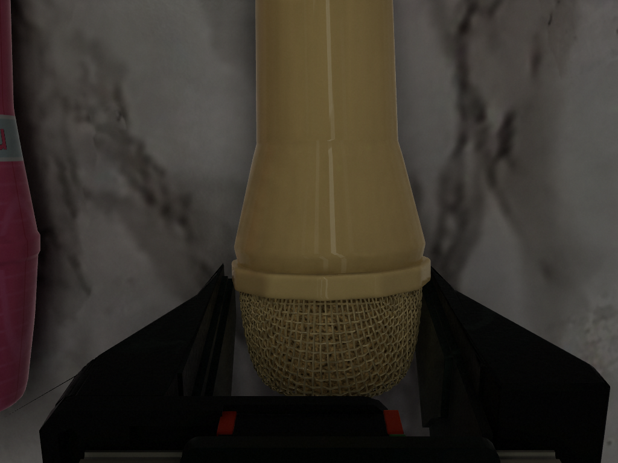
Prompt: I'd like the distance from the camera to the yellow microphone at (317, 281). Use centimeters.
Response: 15.3 cm

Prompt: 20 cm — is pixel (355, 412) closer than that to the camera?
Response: Yes

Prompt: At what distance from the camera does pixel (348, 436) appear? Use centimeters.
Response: 10.9 cm

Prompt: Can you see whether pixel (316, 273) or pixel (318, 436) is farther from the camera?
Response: Pixel (316, 273)

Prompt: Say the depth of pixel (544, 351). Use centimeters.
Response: 13.7 cm

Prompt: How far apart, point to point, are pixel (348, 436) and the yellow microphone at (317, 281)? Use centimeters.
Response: 4.9 cm

